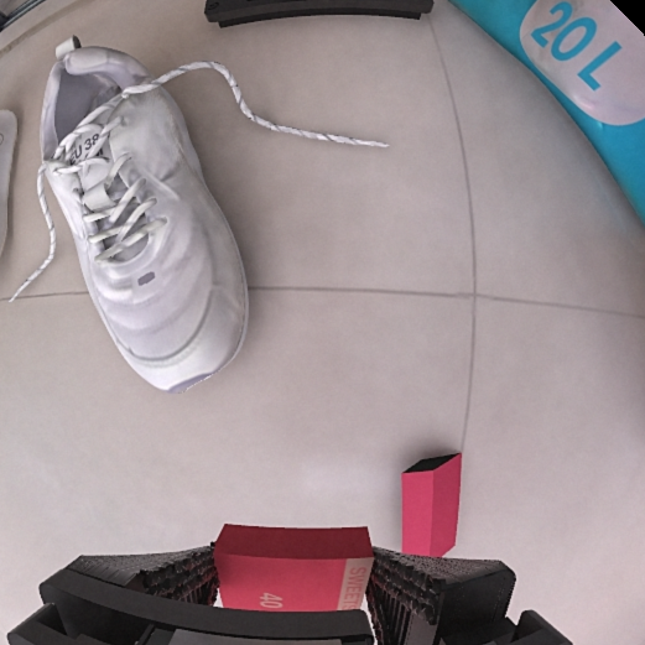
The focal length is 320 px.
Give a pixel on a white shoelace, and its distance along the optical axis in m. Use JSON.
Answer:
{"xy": [47, 212], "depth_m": 0.144}

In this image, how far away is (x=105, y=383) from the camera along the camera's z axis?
0.191 m

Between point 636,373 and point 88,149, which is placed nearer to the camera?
point 88,149

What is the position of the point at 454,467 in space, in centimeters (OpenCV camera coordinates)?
(9.0, 9.5, 18.6)

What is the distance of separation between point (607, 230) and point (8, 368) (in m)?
0.552

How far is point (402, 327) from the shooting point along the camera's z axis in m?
0.191

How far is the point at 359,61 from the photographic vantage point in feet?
0.629

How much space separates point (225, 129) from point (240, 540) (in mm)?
245

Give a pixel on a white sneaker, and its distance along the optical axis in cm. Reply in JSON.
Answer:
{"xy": [100, 176], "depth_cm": 12.6}

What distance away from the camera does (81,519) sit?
19.1 cm

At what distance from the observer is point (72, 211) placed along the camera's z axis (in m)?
0.137

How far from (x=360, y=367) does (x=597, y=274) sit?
0.697 feet

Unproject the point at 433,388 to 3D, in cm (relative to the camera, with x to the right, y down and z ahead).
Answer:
(7.1, 4.1, 19.1)

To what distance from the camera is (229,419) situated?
19.1cm

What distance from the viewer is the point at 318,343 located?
0.627ft

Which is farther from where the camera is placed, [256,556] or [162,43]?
[162,43]

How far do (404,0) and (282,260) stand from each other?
26.1 centimetres

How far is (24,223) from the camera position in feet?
0.630

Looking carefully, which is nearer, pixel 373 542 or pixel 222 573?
pixel 222 573
